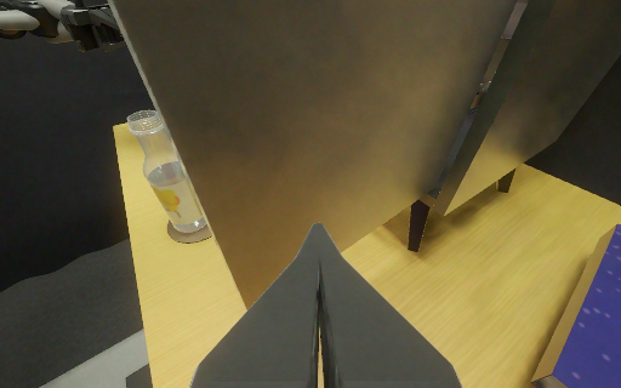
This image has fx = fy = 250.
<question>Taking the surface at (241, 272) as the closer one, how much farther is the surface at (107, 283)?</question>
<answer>Behind the surface at (241, 272), at a greater camera distance, sits the surface at (107, 283), by 39.3 inches.</answer>
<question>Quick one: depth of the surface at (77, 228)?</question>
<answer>The z-distance from the camera to the surface at (77, 228) is 46.0 inches.</answer>
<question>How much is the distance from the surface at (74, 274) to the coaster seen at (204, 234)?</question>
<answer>The Euclidean distance from the surface at (74, 274) to the coaster seen at (204, 234) measures 50.0 inches.</answer>
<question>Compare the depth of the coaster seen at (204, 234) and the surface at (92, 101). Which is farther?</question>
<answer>Of the coaster seen at (204, 234) and the surface at (92, 101), the more distant from the viewpoint is the surface at (92, 101).</answer>
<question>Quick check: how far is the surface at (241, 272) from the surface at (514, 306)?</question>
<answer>The direct distance between the surface at (241, 272) and the surface at (514, 306) works out to 14.9 inches.</answer>
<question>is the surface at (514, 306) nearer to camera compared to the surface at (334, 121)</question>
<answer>No.</answer>
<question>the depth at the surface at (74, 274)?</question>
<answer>Measured from the camera, the surface at (74, 274) is 46.9 inches away.</answer>
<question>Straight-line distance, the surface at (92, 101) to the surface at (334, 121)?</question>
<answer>A straight line from the surface at (92, 101) to the surface at (334, 121) would be 49.0 inches long.</answer>
